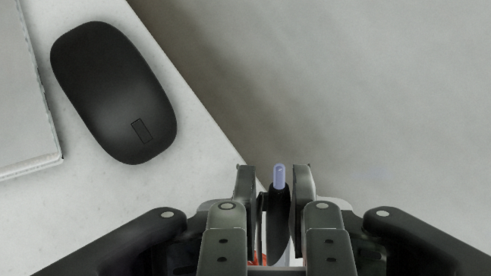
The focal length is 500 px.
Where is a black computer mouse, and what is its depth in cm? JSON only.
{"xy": [121, 128], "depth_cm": 36.4}
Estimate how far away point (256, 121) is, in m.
0.576
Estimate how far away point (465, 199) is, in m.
0.302
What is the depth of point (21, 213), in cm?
36.2
